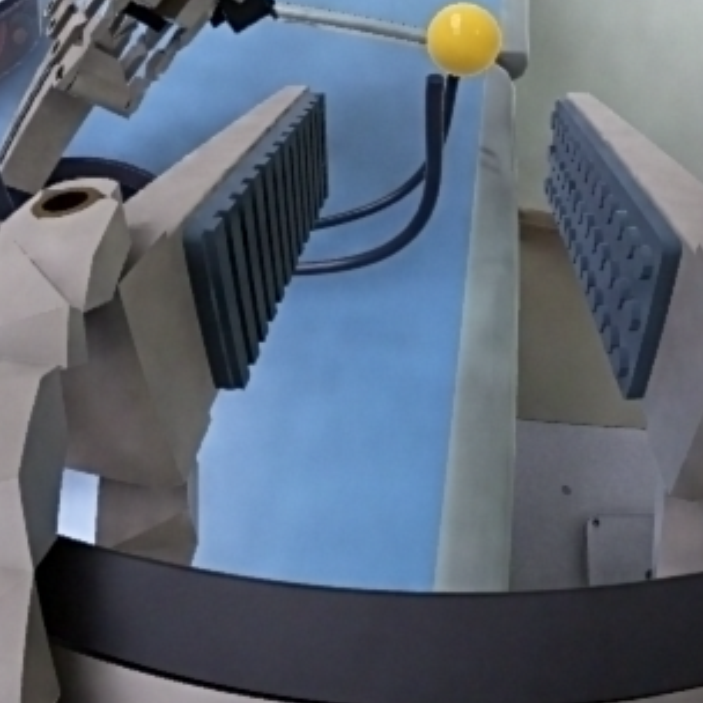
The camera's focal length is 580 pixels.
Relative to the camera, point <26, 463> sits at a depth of 2.2 centimeters.
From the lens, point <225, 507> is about 16.6 centimeters away.
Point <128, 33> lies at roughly 19.2 centimeters from the camera.
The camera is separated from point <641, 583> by 2.0 centimeters.
